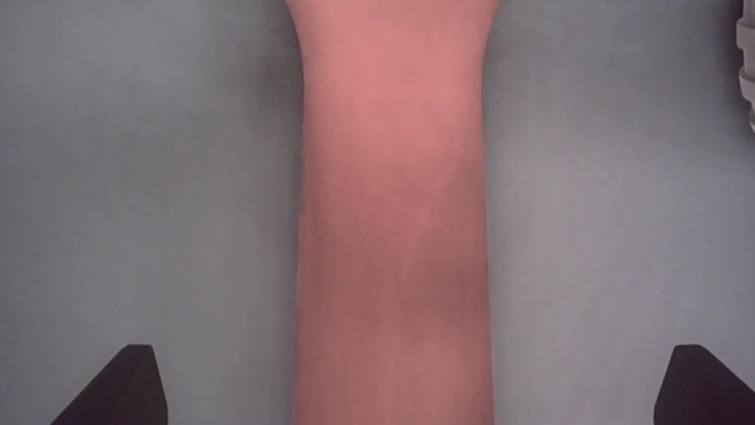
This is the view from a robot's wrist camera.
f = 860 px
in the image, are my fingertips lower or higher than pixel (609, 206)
The fingertips are lower in the image.
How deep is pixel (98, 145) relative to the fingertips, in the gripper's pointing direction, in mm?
Estimated 37 mm.
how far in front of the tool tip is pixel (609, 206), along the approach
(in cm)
Estimated 4.3 cm.
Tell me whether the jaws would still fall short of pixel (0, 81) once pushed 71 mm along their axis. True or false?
False.
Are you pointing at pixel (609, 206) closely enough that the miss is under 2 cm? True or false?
False.
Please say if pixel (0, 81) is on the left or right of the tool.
left
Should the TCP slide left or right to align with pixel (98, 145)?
The answer is left.
